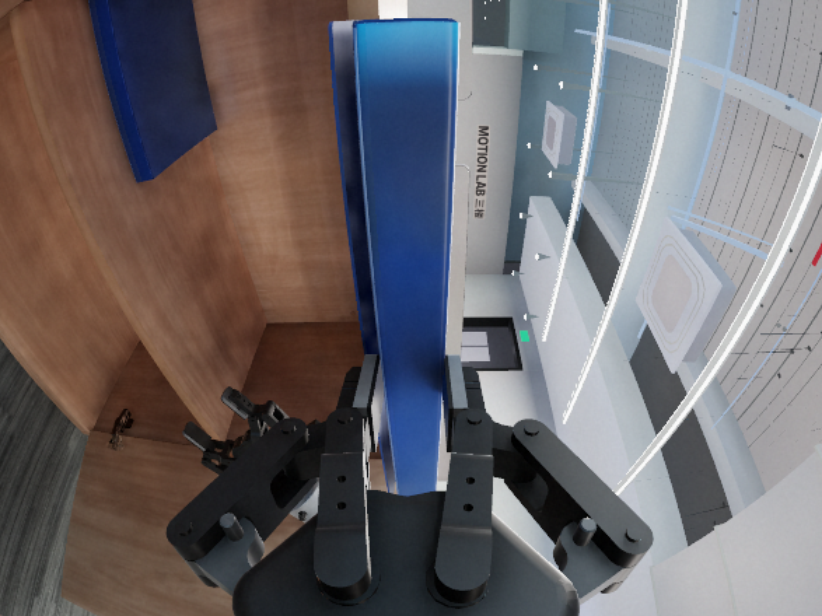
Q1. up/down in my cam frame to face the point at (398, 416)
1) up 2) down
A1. 2

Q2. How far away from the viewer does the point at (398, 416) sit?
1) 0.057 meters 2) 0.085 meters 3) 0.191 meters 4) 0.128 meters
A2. 3

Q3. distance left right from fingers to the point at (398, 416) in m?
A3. left by 0.007 meters

